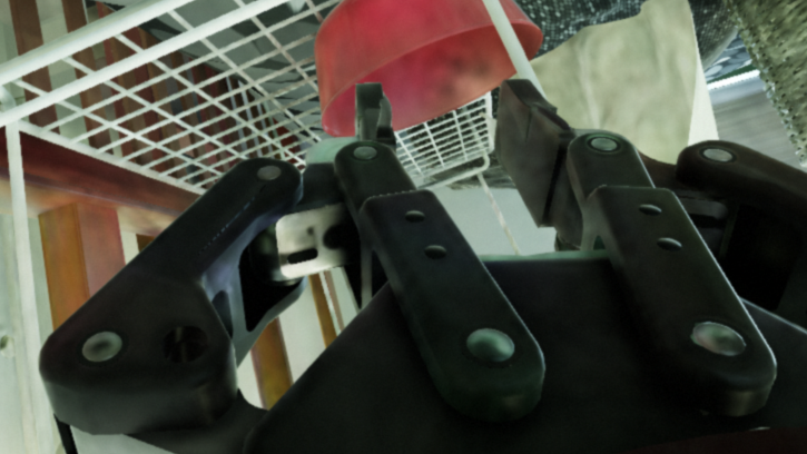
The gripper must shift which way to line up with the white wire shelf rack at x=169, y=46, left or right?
left
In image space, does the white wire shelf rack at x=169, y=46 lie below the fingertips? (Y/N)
N
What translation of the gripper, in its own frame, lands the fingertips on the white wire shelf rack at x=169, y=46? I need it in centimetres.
left: 9.3, down: 1.9, forward: 11.1
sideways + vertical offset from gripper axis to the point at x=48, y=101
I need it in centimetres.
left: 14.8, down: 4.4
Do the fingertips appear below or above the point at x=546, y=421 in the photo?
above
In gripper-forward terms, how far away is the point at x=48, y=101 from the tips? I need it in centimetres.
11.0
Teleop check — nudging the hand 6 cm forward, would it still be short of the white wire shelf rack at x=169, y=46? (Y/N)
Y
